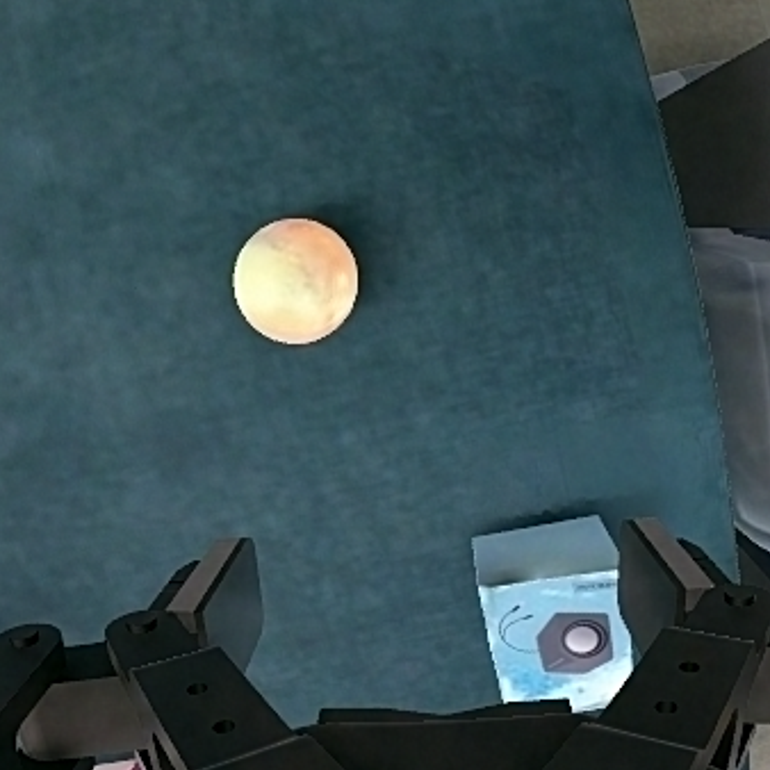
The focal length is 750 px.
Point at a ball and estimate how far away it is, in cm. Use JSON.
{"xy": [297, 304], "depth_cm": 34.9}
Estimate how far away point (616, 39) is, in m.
0.368
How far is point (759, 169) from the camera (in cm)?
52.4
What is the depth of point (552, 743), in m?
0.077
